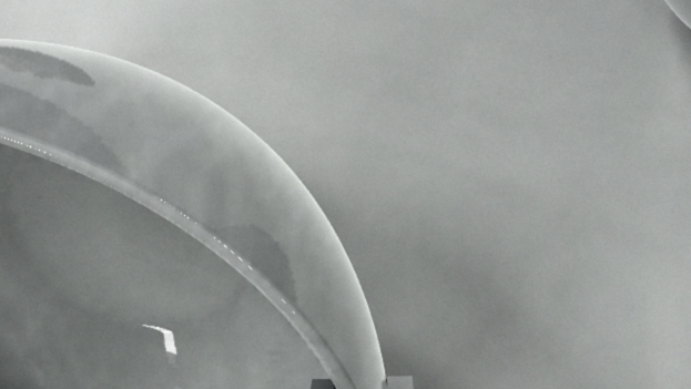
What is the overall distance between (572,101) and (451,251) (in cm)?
5.5

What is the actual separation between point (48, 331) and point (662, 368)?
0.166 metres

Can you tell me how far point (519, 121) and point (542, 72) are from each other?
0.052 feet

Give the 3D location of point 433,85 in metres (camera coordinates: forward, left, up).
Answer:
(0.253, -0.025, 0.032)

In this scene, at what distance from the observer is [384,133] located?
0.253 meters

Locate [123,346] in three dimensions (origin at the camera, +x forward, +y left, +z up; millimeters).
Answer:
(245, 62, -42)

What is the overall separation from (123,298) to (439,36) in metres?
0.117

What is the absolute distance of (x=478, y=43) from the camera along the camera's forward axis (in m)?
0.253

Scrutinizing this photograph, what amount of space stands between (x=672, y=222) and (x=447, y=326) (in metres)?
0.067

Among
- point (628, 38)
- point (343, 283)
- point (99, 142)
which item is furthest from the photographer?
point (628, 38)

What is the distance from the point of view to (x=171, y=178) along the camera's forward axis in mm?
128

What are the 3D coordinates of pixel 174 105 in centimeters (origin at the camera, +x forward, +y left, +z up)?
(14.8, 2.9, 1.5)

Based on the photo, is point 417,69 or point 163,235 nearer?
point 163,235

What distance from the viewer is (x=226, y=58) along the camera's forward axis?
0.266 meters

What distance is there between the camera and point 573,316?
0.233 metres

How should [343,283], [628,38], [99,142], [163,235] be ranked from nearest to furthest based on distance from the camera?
[99,142] < [343,283] < [163,235] < [628,38]

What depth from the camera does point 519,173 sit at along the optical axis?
0.243 meters

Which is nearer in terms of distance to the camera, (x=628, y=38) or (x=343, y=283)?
(x=343, y=283)

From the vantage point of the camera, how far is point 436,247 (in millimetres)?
243

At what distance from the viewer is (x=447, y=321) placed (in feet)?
0.782

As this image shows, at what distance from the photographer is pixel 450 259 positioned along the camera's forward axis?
0.242 meters

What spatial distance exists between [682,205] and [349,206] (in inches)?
3.61
